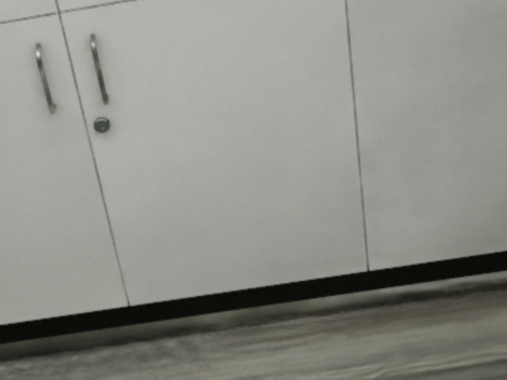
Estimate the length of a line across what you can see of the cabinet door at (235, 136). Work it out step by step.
Actual size ≈ 39.4 cm
Edge pixels: (95, 161), (353, 116)
Size in pixels = √((353 - 95)² + (161 - 116)²) = 262 px
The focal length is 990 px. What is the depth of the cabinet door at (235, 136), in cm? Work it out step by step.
Depth = focal length · actual size / size in pixels = 990 · 39.4 / 262 = 148.9 cm
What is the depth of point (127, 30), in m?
1.406
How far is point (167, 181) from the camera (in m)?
1.531
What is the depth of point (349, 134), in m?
1.490
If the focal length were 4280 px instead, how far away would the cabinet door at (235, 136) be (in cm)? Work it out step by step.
Depth = focal length · actual size / size in pixels = 4280 · 39.4 / 262 = 643.6 cm
